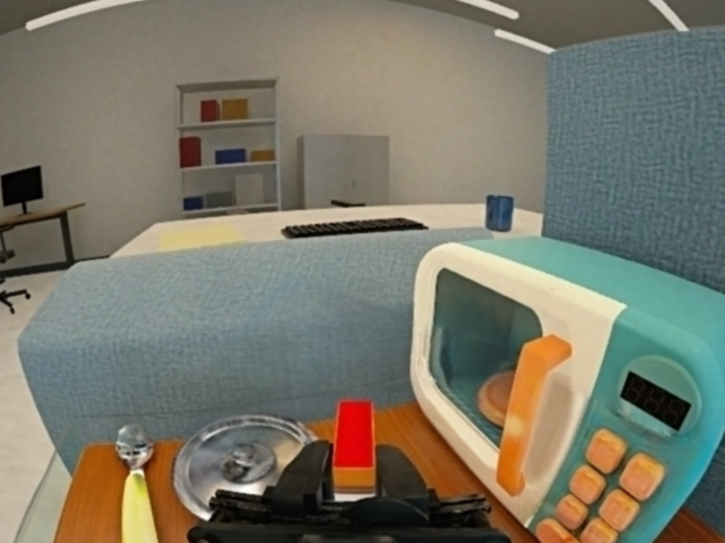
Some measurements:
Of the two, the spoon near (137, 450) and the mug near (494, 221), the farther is the mug.
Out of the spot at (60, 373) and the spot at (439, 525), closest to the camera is the spot at (439, 525).
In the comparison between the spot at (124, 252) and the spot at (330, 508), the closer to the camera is the spot at (330, 508).
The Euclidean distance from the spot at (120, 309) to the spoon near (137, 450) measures 14.5 centimetres.
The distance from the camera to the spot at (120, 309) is 28.9 centimetres.
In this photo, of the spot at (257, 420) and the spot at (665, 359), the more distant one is the spot at (257, 420).
